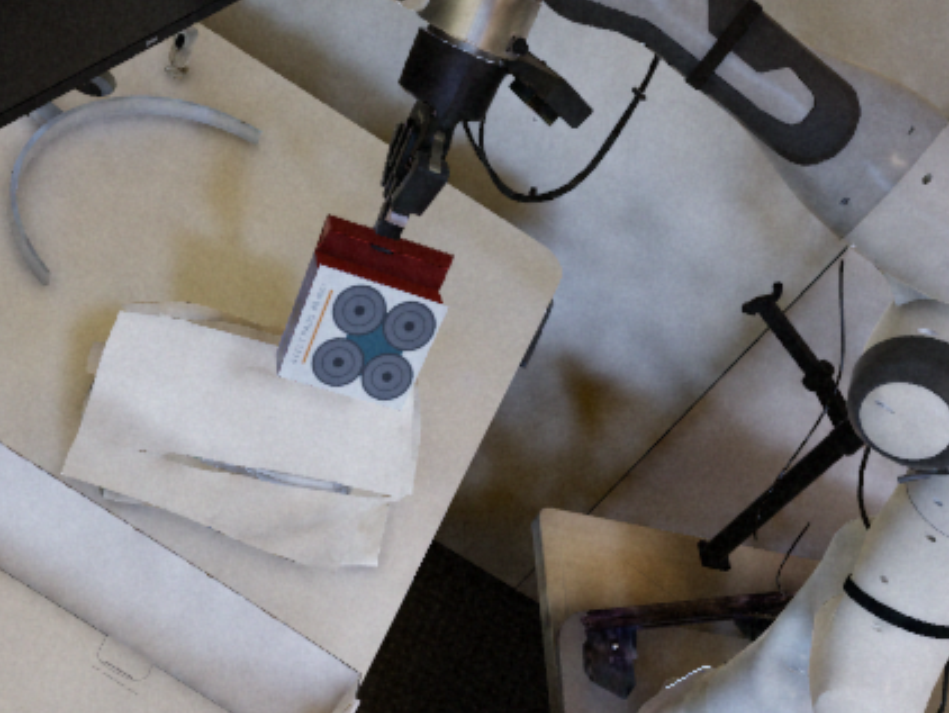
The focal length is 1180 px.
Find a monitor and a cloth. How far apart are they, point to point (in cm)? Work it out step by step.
Monitor: at (1, 52), depth: about 105.3 cm
Cloth: at (151, 385), depth: about 112.9 cm
Offset across the image: about 31.0 cm
Depth offset = 112.9 - 105.3 = 7.6 cm
Distance = sqrt(offset across the image^2 + depth offset^2) = sqrt(31.0^2 + 7.6^2) = 31.9 cm
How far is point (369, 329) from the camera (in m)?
1.015
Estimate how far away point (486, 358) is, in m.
1.519
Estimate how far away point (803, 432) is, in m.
2.001
